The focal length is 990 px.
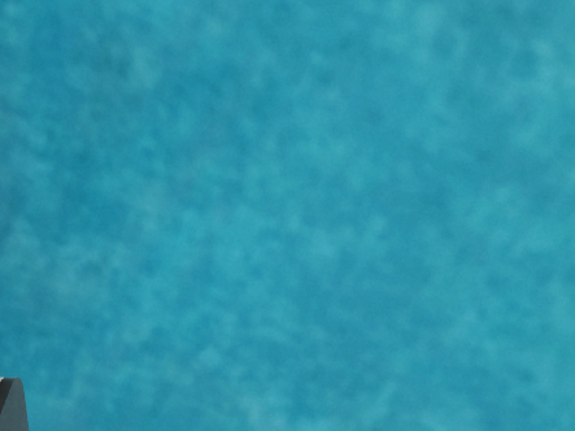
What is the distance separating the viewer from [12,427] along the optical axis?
12.3cm

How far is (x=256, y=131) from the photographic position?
0.381 m

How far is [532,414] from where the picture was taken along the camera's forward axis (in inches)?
17.51

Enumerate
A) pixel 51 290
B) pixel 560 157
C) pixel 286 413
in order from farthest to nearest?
pixel 286 413 > pixel 51 290 > pixel 560 157

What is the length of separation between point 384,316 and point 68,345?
137 millimetres

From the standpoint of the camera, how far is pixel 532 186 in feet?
1.286

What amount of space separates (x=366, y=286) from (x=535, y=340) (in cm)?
7.8

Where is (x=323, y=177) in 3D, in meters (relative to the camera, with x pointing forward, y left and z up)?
(0.390, -0.014, 0.015)

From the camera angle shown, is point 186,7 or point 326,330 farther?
point 326,330

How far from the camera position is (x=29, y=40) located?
0.363 meters

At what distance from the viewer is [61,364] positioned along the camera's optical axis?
1.417 feet

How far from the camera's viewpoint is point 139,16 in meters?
0.359

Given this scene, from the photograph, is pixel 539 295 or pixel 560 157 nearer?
pixel 560 157

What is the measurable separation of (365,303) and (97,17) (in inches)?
6.31

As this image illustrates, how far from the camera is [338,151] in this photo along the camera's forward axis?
0.385m

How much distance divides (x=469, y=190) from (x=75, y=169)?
0.155 metres

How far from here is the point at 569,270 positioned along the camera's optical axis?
1.345 feet

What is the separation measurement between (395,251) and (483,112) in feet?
0.223

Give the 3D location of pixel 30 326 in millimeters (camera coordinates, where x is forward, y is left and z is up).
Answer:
(423, 110, -48)

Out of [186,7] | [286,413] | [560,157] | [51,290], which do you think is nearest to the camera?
[186,7]

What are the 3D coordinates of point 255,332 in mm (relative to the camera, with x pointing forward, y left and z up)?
(424, 14, -50)

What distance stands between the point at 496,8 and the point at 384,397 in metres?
0.179

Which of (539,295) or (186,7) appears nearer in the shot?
(186,7)
